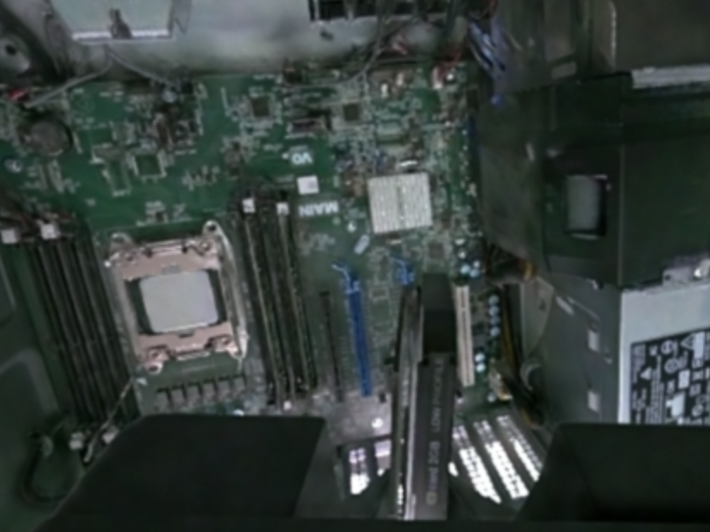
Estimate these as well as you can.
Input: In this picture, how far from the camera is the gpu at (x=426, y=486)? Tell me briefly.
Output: The camera sees the gpu at (x=426, y=486) at a depth of 11.7 centimeters.
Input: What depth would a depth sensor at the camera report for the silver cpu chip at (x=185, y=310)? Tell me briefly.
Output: The z-distance from the camera to the silver cpu chip at (x=185, y=310) is 33.1 centimeters.
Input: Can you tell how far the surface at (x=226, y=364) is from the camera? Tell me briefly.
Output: The camera sees the surface at (x=226, y=364) at a depth of 35.3 centimeters.
